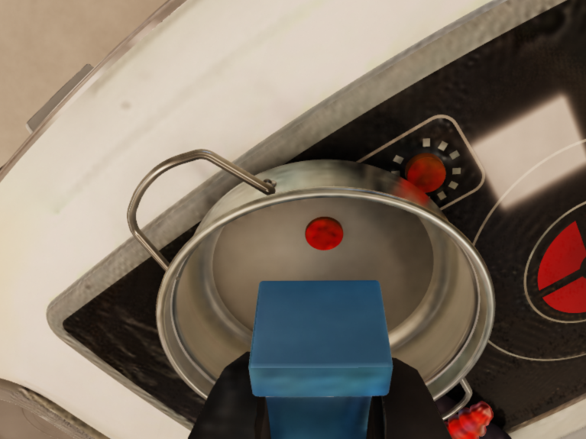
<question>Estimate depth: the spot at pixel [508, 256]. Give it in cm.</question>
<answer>Roughly 16.3 cm.</answer>
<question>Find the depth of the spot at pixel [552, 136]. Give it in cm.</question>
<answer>13.8 cm, roughly.</answer>
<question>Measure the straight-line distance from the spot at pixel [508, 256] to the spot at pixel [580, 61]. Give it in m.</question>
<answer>Around 0.072 m.</answer>
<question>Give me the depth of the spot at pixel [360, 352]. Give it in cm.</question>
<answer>Its depth is about 9.8 cm.</answer>
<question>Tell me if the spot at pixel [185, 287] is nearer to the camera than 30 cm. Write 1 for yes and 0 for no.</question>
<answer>1</answer>
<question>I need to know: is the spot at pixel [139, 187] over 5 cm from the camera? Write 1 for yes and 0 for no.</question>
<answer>1</answer>
